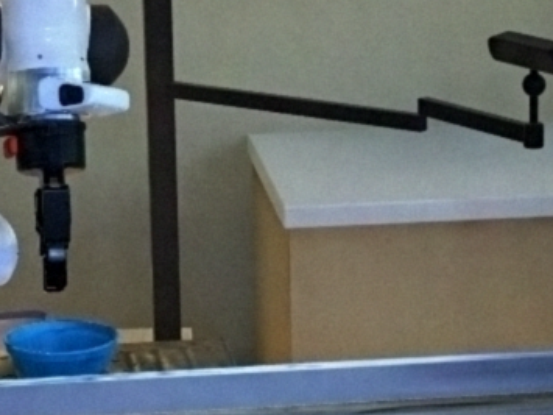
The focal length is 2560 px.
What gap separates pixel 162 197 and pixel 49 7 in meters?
0.853

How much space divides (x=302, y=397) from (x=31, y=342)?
52.1 cm

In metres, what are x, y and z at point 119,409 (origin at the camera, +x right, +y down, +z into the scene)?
(-0.134, 0.172, 2.183)

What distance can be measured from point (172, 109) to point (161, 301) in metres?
0.270

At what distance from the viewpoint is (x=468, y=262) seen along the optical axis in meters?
4.495

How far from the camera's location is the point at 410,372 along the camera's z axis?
7.233 feet

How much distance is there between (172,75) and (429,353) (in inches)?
47.90

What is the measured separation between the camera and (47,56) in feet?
8.765

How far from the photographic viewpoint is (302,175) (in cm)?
464.2

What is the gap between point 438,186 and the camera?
4536 millimetres

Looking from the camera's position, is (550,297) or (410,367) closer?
(410,367)

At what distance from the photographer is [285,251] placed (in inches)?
177.00

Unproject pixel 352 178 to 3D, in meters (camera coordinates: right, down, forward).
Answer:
(0.137, -0.052, 4.610)

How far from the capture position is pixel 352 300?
4.487 m

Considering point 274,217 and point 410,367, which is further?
point 274,217

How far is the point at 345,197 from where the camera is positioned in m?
4.468

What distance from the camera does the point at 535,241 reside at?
450.0 centimetres

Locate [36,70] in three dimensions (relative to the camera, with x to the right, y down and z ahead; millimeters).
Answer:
(-250, -142, 2668)

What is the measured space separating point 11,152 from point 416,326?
1929 mm

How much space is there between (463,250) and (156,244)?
1090mm
